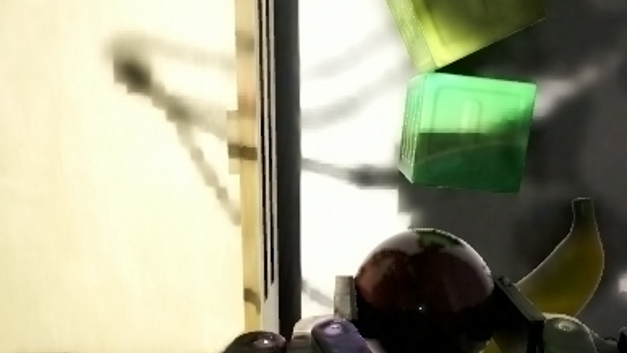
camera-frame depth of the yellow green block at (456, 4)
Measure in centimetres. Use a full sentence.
The yellow green block at (456, 4) has a depth from the camera of 18.3 centimetres.
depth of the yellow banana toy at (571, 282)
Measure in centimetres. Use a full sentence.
The yellow banana toy at (571, 282) has a depth from the camera of 22.1 centimetres.
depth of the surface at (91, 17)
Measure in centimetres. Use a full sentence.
The surface at (91, 17) has a depth from the camera of 24.2 centimetres.
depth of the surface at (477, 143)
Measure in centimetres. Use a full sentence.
The surface at (477, 143) has a depth from the camera of 19.1 centimetres.
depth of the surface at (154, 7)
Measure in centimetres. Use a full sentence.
The surface at (154, 7) has a depth from the camera of 23.8 centimetres.
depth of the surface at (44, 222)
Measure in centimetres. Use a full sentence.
The surface at (44, 222) has a depth from the camera of 26.2 centimetres.
